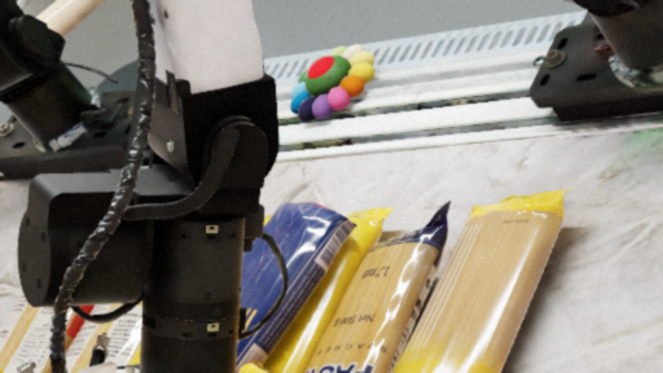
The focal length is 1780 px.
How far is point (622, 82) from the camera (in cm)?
115.7
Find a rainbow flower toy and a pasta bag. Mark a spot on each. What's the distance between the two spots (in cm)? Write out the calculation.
Rainbow flower toy: at (317, 91), depth ≈ 138.7 cm
Pasta bag: at (352, 336), depth ≈ 112.6 cm
Difference in the image plane ≈ 17.0 cm
Depth difference = 138.7 - 112.6 = 26.1 cm
Distance = sqrt(difference in the image plane^2 + depth difference^2) = sqrt(17.0^2 + 26.1^2) = 31.1 cm
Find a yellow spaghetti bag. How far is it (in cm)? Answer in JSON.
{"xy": [500, 253], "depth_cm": 110.6}
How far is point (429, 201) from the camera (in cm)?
123.6
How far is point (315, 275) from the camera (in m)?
1.174
